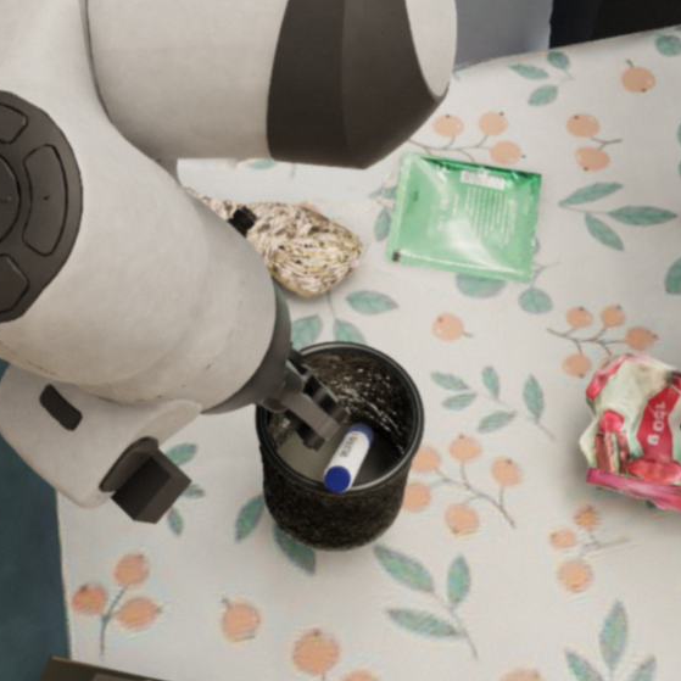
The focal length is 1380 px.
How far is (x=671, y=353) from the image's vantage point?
3.005ft

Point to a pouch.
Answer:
(629, 398)

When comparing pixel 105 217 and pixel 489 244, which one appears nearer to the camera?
pixel 105 217

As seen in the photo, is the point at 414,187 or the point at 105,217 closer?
the point at 105,217

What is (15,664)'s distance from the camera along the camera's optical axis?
2.619 feet

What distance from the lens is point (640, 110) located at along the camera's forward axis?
39.90 inches

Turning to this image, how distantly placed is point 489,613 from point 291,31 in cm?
47.4

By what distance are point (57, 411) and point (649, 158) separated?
1.871 feet

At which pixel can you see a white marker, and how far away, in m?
(350, 457), 0.709 m

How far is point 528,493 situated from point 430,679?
135 mm

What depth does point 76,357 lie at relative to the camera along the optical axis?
46.1 cm

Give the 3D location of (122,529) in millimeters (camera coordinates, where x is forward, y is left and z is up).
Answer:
(841, 134, -116)

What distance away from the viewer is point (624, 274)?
0.944m

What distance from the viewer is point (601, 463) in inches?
31.76

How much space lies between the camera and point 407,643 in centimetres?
81.3

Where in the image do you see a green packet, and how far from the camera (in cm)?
[481,217], 95.1 cm

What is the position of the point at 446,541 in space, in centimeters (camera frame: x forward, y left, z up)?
(84.5, -6.5, -12.4)

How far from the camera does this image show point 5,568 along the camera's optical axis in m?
0.826

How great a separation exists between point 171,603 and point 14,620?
0.304 ft
